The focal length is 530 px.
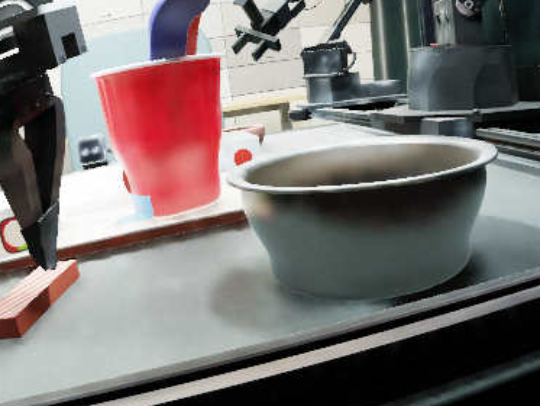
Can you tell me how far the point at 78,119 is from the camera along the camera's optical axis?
138.5cm

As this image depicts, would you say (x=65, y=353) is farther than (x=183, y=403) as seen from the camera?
Yes

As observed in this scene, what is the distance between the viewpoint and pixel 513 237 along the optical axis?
0.25 metres

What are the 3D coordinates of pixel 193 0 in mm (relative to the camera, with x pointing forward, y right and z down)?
(331, -53, -132)

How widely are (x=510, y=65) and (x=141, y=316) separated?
0.50 meters

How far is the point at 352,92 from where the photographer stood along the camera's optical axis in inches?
42.28

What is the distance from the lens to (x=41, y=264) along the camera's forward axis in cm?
24.0

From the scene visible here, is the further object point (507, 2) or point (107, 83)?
point (507, 2)

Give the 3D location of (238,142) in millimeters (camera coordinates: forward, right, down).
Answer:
(512, -31, -58)

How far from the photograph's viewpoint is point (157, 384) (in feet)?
0.46

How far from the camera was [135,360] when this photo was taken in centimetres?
18.8

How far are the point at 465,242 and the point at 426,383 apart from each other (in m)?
0.09

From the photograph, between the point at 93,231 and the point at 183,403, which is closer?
the point at 183,403

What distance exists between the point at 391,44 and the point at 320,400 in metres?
1.16

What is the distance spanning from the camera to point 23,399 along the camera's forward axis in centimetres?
13.5

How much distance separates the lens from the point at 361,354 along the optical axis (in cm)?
13.4

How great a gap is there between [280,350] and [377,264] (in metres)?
0.07
